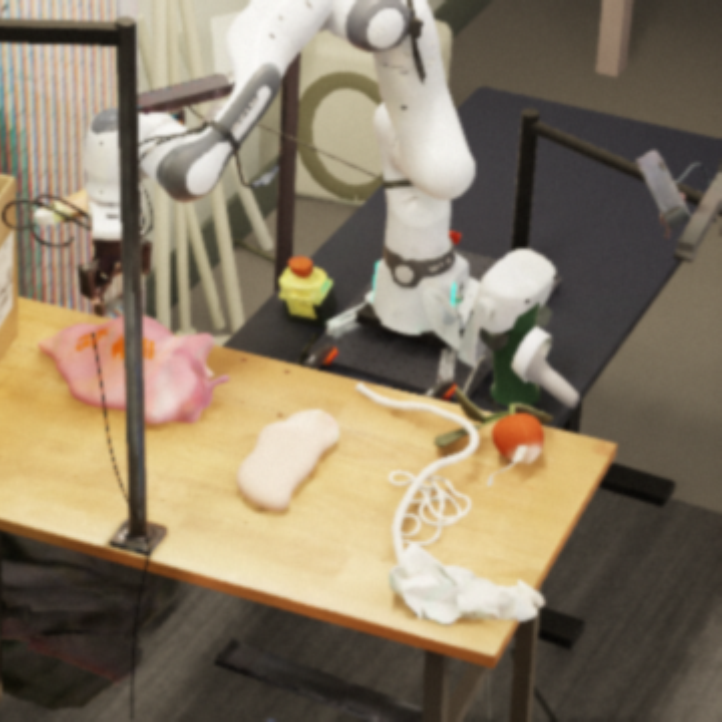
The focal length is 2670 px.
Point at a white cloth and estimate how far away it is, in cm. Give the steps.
Pixel: (430, 598)
Edges: (389, 571), (530, 619)
Apparent size = sqrt((530 - 389)^2 + (619 - 571)^2) = 149 px
Real size: about 21.6 cm
Depth = focal length * real size / apparent size = 2670 * 21.6 / 149 = 387.1 cm
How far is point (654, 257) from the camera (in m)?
4.98
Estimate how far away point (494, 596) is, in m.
3.90
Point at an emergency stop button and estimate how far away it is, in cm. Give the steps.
Pixel: (307, 285)
Edges: (308, 259), (308, 324)
Apparent size = 324 - 259 = 65 px
Real size: about 11.7 cm
Depth = focal length * real size / apparent size = 2670 * 11.7 / 65 = 480.6 cm
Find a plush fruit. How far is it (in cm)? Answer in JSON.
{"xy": [524, 426], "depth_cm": 419.6}
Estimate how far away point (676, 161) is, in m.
5.30
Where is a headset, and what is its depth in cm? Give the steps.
Pixel: (506, 285)
Edges: (436, 332), (553, 284)
Apparent size = sqrt((553 - 436)^2 + (332 - 284)^2) = 126 px
Real size: about 21.4 cm
Depth = focal length * real size / apparent size = 2670 * 21.4 / 126 = 453.5 cm
